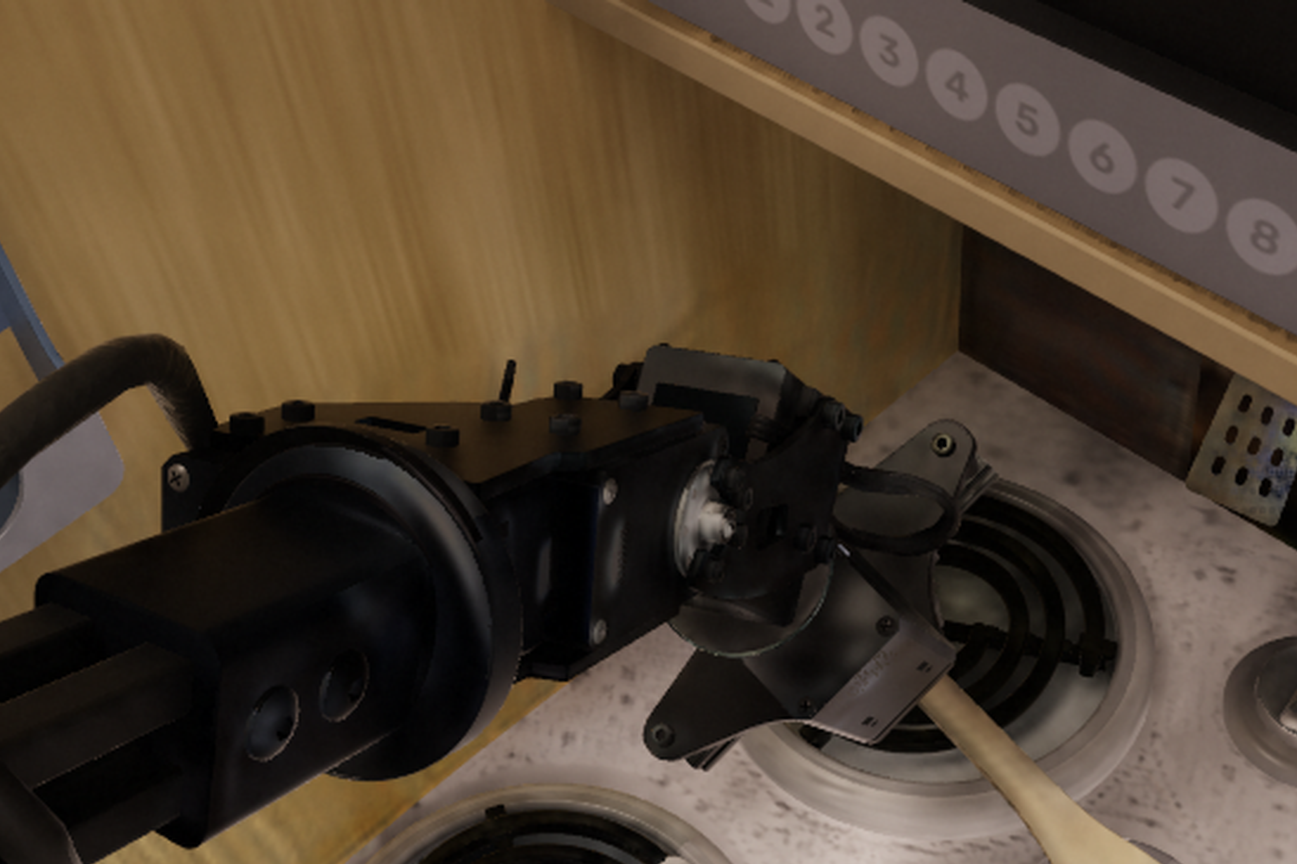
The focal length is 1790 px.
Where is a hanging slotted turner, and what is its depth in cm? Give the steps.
Location: (1203, 484)
Edges: (1209, 430), (1296, 469)
Span in the image = sqrt((1296 - 1209)**2 + (469 - 430)**2) = 95 px
Actual span ~ 2.9 cm
Depth = focal length * actual span / span in the image = 1790 * 2.9 / 95 = 54.6 cm
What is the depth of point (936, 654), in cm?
37.1
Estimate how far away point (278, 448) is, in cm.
23.4
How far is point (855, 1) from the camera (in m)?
0.331
